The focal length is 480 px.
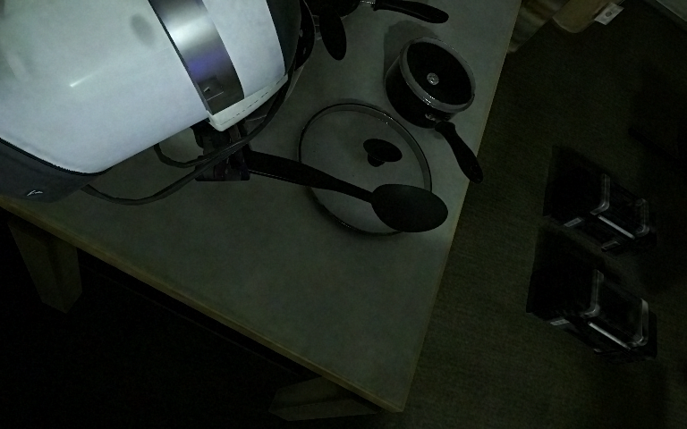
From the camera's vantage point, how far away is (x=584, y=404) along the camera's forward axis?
1.346m

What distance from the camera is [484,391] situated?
1226 mm

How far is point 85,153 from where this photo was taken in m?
0.216

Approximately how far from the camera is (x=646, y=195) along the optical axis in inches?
74.25

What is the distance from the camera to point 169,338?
3.175 feet

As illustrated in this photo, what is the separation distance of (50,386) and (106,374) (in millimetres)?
89

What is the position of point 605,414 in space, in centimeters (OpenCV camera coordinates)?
(74.1, 56.7, 136.3)

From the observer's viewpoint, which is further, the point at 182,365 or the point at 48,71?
the point at 182,365

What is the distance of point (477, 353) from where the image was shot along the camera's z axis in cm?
126.3

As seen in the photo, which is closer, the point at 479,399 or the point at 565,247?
the point at 479,399

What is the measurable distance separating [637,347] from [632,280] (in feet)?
1.323

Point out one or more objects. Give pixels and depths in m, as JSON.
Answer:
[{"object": "small black saucepan", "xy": [409, 110], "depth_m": 0.812}, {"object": "small glass lid", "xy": [429, 67], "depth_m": 0.840}, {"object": "black cooking spoon", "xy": [399, 213], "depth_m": 0.600}]

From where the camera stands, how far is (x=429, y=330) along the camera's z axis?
1230 millimetres

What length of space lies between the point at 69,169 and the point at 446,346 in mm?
1144

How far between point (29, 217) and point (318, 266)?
1.148 feet

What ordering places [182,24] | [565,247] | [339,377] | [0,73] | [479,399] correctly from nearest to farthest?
[0,73], [182,24], [339,377], [479,399], [565,247]

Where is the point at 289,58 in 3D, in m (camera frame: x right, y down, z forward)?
(-0.027, -0.079, 0.242)

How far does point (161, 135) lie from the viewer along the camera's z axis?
0.778 feet
